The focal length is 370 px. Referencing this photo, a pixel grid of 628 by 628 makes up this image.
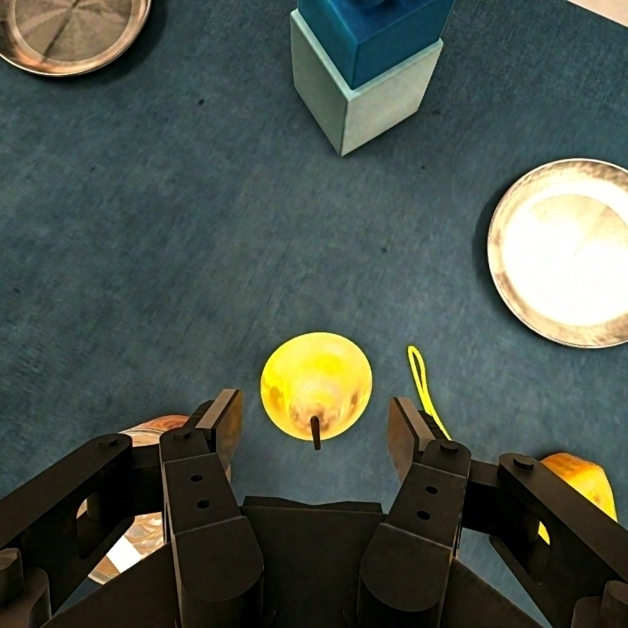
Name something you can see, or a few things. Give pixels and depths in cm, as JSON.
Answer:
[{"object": "pale block", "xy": [338, 107], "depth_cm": 23.8}, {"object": "yellow pear", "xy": [323, 372], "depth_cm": 19.9}]

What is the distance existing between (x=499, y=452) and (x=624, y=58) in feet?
1.053

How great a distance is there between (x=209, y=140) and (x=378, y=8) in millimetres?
153

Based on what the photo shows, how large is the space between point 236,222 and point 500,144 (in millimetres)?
211

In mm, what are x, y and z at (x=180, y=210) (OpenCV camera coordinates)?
(-101, -79, 284)

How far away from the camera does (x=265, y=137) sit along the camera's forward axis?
28.9 centimetres

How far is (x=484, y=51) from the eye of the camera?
0.968 ft

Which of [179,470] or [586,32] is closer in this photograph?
[179,470]

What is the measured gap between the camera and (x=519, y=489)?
9.3cm

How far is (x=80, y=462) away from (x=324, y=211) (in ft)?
0.760

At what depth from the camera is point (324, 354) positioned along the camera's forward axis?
0.209 m

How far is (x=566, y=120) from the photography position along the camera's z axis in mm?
289

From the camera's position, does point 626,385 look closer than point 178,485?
No

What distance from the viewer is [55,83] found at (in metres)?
0.295

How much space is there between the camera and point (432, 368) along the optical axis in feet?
0.890

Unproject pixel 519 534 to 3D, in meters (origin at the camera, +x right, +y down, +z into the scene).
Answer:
(0.054, 0.058, 0.098)

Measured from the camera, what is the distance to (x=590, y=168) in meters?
0.275

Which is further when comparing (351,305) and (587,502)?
(351,305)
